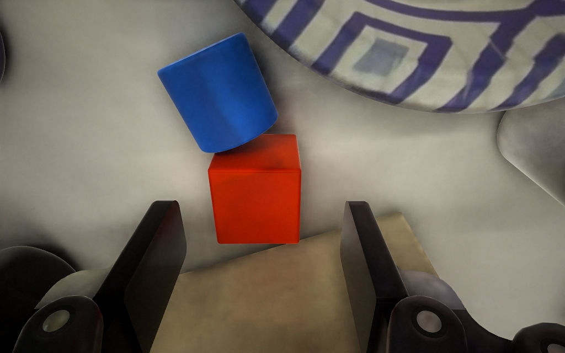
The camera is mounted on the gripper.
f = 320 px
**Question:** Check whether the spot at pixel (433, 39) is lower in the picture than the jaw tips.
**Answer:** no

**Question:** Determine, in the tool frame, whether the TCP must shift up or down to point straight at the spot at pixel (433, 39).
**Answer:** up

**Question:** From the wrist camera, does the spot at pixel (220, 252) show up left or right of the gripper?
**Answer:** left

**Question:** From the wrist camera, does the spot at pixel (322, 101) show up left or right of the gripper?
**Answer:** right

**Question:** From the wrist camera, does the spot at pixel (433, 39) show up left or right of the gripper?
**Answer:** right

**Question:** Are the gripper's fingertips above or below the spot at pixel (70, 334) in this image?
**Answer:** above

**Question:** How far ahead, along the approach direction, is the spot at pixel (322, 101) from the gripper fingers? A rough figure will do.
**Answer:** roughly 3 cm

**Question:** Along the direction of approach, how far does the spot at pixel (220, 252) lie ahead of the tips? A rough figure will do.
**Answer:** roughly 3 cm

